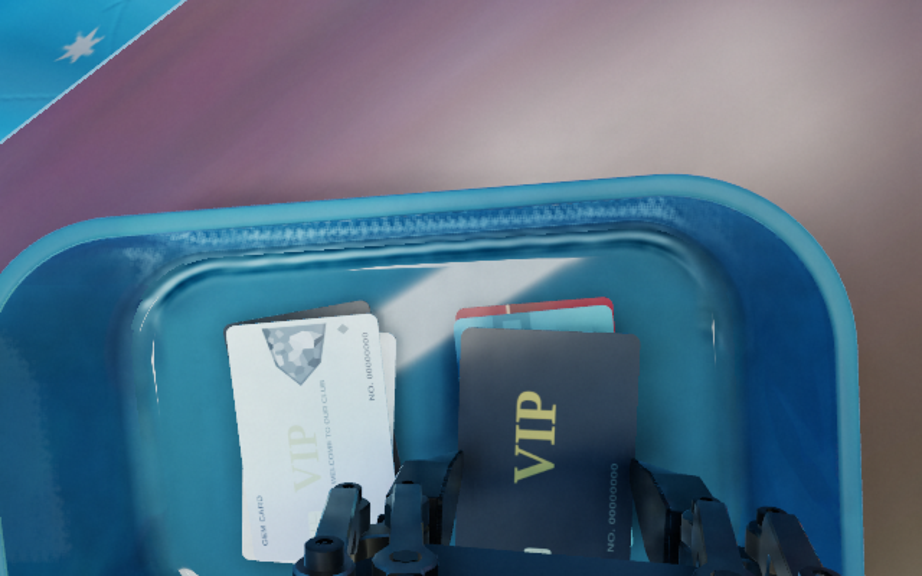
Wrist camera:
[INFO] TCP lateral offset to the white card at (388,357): Left by 2.1 in
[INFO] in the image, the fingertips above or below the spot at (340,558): Above
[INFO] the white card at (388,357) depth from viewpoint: 10.5 in
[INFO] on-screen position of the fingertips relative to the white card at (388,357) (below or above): Below
